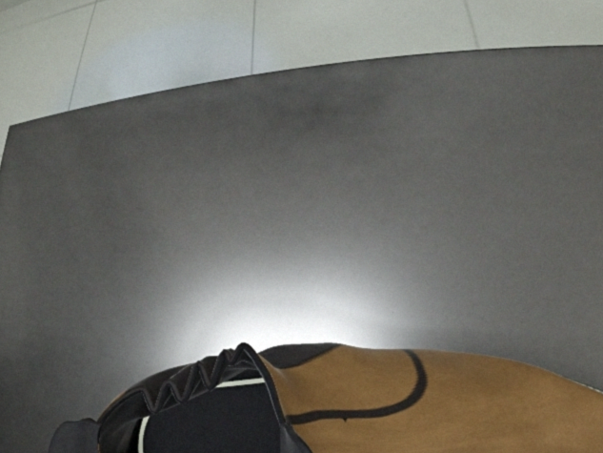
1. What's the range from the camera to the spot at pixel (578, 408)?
20 centimeters
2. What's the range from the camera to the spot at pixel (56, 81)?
147 centimeters
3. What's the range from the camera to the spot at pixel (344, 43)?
128 centimeters
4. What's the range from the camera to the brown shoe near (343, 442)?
17 centimeters
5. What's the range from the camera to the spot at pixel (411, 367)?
21 centimeters
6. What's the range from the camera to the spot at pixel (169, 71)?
137 centimeters
